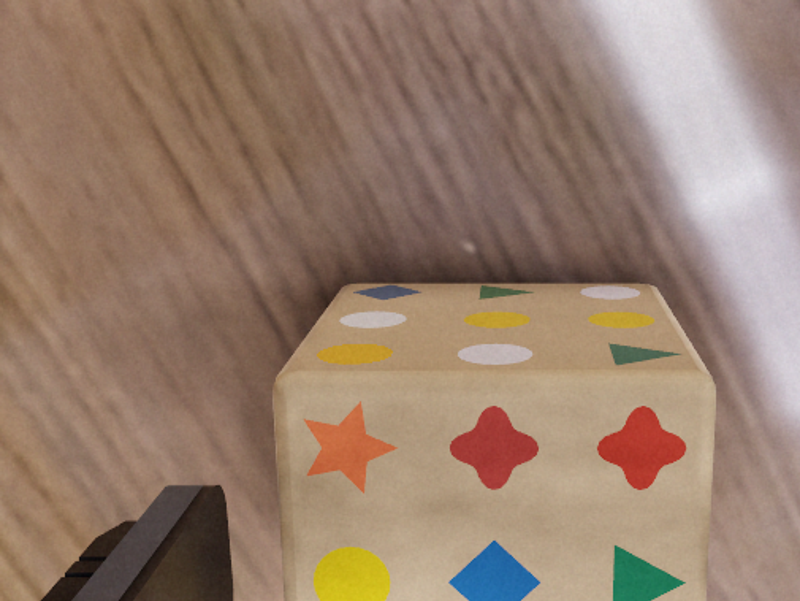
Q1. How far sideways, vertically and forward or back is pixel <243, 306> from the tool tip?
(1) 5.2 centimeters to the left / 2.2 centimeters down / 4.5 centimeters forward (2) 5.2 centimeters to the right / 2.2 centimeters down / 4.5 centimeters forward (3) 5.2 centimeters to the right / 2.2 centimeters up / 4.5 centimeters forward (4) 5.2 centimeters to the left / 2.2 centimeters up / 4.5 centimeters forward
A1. 4

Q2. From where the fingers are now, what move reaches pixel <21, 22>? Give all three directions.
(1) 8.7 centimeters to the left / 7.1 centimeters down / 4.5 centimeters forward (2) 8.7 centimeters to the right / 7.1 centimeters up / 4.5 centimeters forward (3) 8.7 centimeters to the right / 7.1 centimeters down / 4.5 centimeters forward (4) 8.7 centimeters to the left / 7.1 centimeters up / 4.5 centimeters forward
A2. 4

